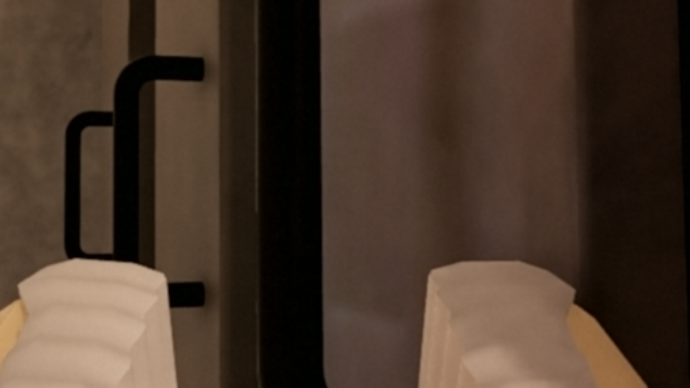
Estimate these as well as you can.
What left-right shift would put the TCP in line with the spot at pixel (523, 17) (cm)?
right 3.2 centimeters

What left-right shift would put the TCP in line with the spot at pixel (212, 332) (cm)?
left 3.3 centimeters

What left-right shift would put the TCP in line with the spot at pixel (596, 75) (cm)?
right 4.0 centimeters

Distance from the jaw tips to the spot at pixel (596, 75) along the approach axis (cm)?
approximately 1.9 centimeters

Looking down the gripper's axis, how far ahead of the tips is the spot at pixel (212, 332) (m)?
approximately 0.172 meters

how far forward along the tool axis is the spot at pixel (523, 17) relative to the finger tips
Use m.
approximately 0.034 meters

